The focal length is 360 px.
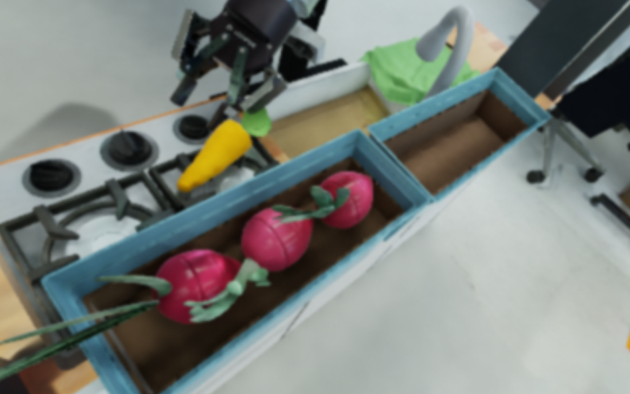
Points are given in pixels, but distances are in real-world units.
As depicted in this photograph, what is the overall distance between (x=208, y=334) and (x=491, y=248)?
4.118ft

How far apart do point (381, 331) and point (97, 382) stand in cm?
86.9

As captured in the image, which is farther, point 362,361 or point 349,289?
point 349,289

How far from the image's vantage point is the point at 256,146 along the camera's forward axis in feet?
1.625

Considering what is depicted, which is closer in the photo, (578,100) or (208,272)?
(208,272)

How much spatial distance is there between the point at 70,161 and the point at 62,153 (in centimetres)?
1.3

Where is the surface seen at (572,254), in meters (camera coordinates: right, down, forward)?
(1.054, 0.237, 1.358)

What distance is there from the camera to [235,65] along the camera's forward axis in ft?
1.454

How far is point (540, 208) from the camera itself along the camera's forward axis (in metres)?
1.459

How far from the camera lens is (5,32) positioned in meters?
1.267

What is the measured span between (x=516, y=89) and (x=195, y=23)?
1.342ft

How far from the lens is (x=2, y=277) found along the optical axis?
14.18 inches

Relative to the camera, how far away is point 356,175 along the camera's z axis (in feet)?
1.036

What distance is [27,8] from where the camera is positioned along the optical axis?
1.346 meters

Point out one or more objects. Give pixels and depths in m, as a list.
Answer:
- stove knob (140, 146): 0.438 m
- toy carrot (221, 156): 0.419 m
- teal planter box (472, 137): 0.482 m
- toy radish (208, 278): 0.236 m

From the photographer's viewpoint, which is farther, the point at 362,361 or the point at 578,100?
the point at 578,100

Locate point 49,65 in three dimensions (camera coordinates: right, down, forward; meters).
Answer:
(-0.800, -0.395, 1.237)

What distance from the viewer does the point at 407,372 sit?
952 millimetres
